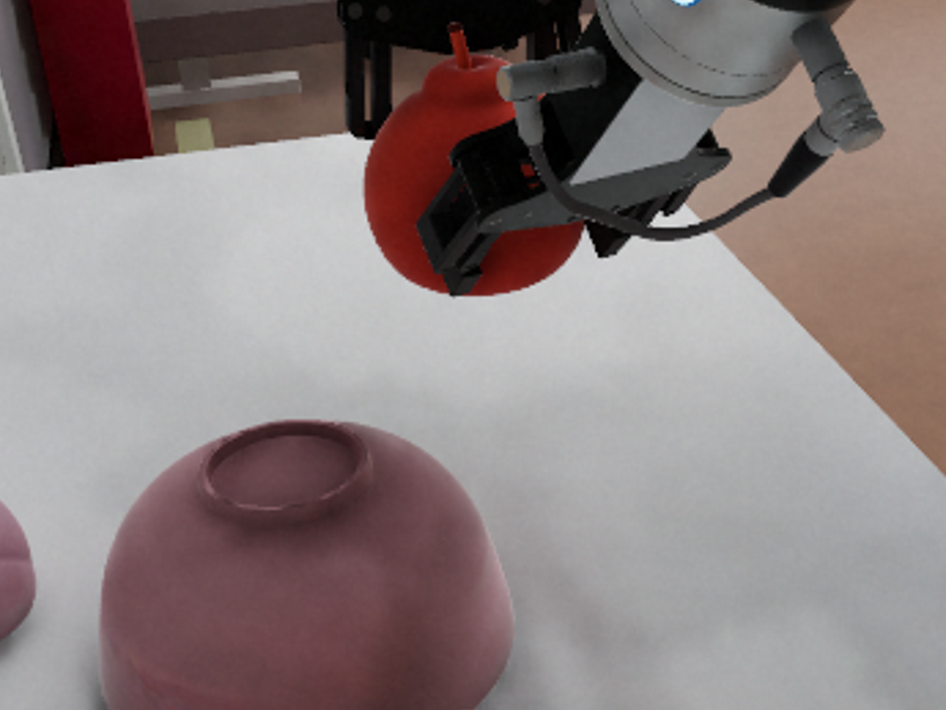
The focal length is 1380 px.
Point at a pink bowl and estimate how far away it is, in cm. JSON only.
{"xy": [281, 590], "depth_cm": 42.7}
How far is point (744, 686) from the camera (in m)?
0.470
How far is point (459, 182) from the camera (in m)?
0.425
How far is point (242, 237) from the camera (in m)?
0.813
